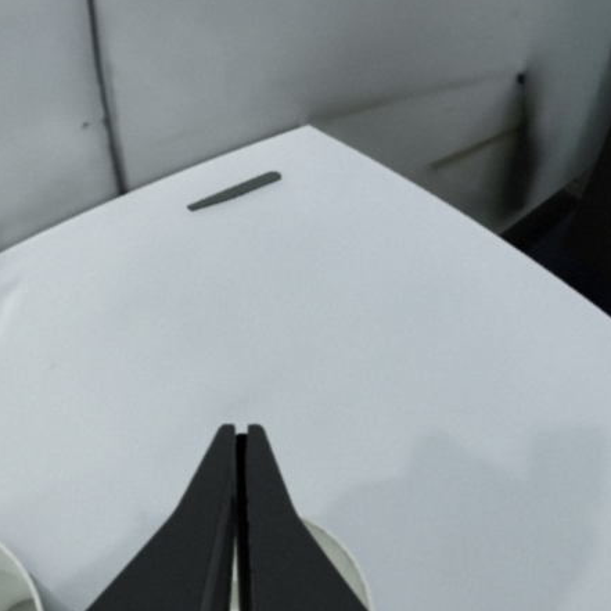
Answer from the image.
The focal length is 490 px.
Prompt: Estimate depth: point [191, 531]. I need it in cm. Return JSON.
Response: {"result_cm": 6.9}

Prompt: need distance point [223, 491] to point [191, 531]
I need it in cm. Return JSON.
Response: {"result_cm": 1.2}

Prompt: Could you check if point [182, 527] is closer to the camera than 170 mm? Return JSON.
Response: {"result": true}

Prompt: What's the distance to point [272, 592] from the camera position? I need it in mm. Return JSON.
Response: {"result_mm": 58}

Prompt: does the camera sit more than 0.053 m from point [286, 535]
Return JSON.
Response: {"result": true}

